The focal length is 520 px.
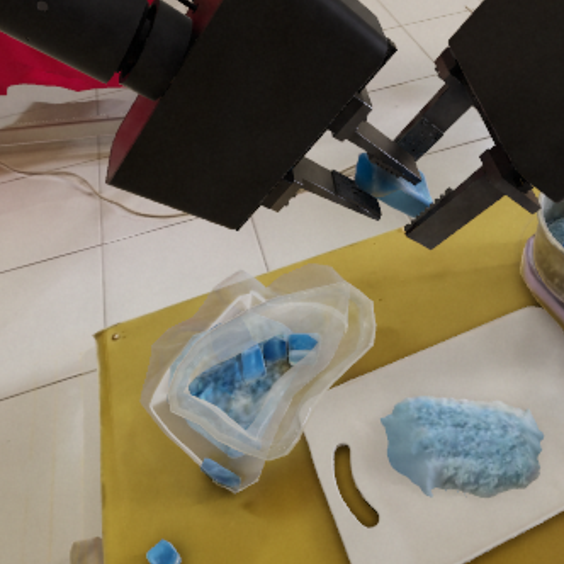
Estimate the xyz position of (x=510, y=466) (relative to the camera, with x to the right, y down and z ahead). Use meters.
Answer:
(0.210, 0.168, 0.444)

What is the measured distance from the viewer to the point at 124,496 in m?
0.530

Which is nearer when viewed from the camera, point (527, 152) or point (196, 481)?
point (527, 152)

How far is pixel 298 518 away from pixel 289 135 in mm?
361

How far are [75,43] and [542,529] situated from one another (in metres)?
0.484

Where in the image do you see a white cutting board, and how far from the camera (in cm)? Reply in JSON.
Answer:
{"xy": [512, 349], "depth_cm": 52.8}

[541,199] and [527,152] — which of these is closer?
[527,152]

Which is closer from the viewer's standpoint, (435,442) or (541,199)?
(435,442)

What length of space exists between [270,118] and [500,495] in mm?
387

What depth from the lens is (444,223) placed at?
0.967 feet

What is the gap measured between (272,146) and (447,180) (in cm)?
89.6

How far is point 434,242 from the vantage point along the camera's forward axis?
308mm

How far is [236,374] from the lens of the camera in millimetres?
575

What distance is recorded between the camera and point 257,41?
0.227 meters

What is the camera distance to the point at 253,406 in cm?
54.8

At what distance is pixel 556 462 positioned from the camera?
0.447 meters

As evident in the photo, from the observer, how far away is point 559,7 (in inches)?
9.52

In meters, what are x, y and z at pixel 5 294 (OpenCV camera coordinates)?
(-0.510, 0.023, 1.098)
